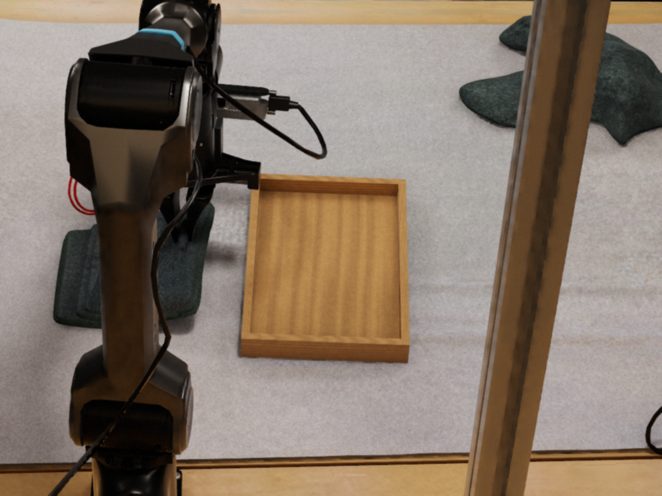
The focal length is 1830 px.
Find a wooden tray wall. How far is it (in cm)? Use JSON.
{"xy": [359, 354], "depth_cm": 174.6}
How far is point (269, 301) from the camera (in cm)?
179.6
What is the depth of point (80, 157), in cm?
136.9
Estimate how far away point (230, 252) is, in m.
1.859
